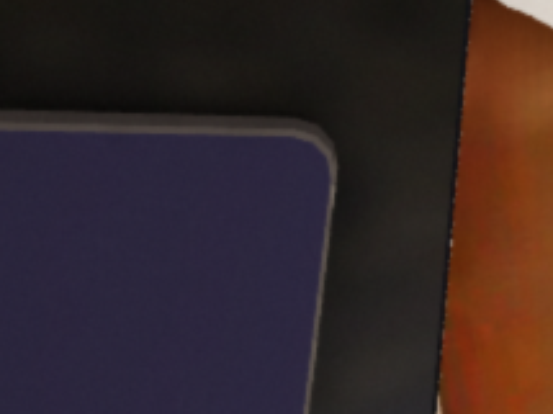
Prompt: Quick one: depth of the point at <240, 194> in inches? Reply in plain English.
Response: Around 10.7 inches.

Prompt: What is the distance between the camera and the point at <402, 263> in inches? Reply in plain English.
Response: It's about 11.5 inches away.

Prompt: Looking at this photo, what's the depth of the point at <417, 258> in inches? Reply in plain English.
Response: Roughly 11.6 inches from the viewpoint.

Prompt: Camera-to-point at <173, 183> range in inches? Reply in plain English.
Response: Approximately 10.6 inches.

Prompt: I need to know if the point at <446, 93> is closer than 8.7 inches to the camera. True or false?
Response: False

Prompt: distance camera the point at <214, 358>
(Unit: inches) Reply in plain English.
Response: Roughly 11.2 inches from the viewpoint.

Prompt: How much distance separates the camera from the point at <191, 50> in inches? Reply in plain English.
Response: Depth: 10.6 inches.

